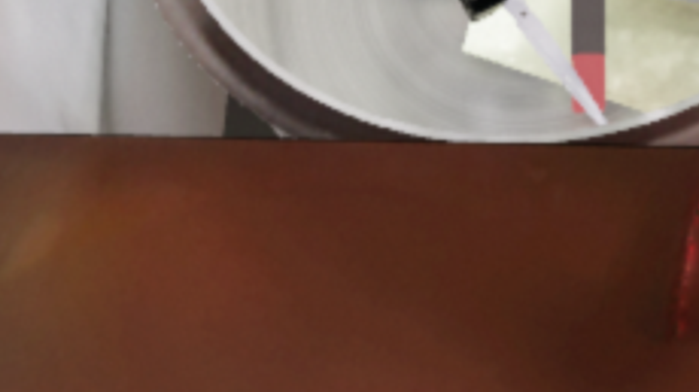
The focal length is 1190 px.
<question>How much distance separates the camera from the pink scissors seen at <578, 86>?
(A) 140.6cm
(B) 270.6cm
(C) 73.1cm</question>
<answer>C</answer>
<question>How much distance separates the camera from the vegetable peeler seen at <591, 13>?
(A) 75.0cm
(B) 52.4cm</question>
<answer>A</answer>
<question>How much distance separates the camera from pixel <487, 107>?
(A) 161.7cm
(B) 75.9cm
(C) 344.6cm</question>
<answer>B</answer>
